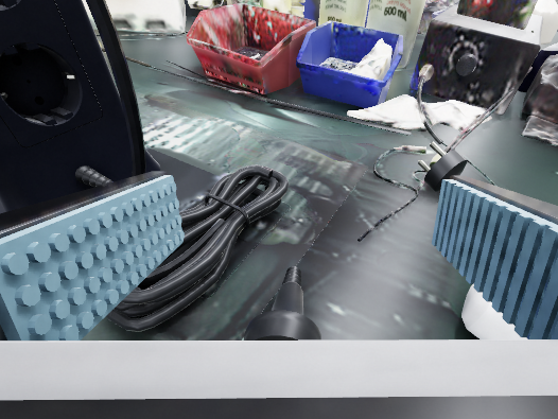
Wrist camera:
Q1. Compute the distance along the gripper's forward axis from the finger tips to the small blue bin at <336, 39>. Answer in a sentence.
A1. The small blue bin at <336, 39> lies ahead of the gripper tips, along the gripper axis, by 36.5cm.

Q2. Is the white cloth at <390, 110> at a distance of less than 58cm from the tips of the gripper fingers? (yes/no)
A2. Yes

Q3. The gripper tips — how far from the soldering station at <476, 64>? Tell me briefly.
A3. The soldering station at <476, 64> sits 36.1cm from the gripper's fingertips.

